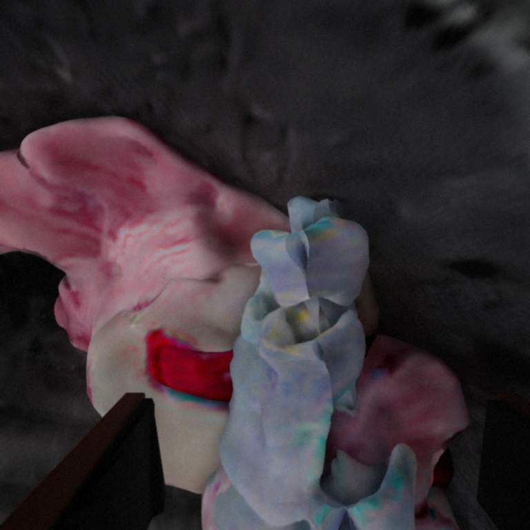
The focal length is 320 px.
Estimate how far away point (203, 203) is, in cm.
14.2
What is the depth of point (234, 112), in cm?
10.8
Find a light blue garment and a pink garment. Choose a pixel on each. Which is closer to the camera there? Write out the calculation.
Light blue garment: pixel (279, 355), depth ≈ 8.9 cm
Pink garment: pixel (166, 219), depth ≈ 13.6 cm
Depths: 8.9 < 13.6
Closer: light blue garment
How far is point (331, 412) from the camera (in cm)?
8.9
